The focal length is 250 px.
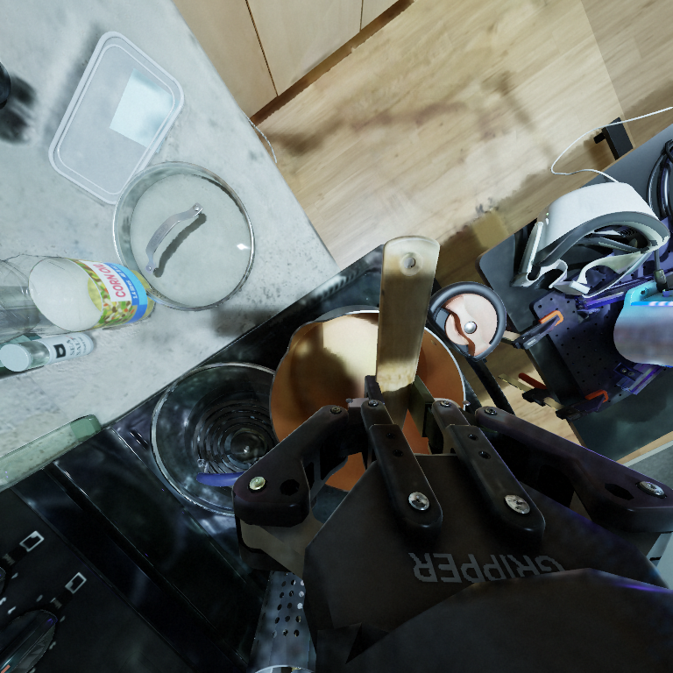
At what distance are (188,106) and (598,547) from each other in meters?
0.60

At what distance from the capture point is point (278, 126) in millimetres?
1138

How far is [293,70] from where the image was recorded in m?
0.93

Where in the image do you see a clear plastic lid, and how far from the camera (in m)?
[125,100], 0.385 m

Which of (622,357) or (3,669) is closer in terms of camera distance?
(3,669)

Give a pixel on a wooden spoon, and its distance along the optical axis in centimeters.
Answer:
(406,344), 13.9 centimeters

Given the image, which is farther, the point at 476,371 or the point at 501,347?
the point at 501,347

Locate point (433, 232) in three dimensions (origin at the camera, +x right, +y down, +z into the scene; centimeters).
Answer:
(47.5, -50.9, 121.6)

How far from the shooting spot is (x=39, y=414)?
46.3 centimetres

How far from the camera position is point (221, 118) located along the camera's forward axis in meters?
0.39

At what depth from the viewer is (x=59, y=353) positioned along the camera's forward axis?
40.7cm

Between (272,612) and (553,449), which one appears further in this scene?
(272,612)

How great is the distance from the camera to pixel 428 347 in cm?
35.1

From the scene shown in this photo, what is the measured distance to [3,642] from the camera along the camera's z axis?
9.69 inches

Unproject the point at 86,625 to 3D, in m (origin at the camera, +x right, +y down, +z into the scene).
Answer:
(-0.297, 0.343, 0.295)

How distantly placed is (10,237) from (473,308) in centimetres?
74.1

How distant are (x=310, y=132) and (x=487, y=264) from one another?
1.10 m

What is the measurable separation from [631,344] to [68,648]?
949mm

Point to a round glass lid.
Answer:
(167, 208)

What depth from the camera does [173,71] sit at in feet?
1.25

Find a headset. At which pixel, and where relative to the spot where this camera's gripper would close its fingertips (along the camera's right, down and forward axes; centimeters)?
(582,221), offset (37.7, -22.9, 25.1)
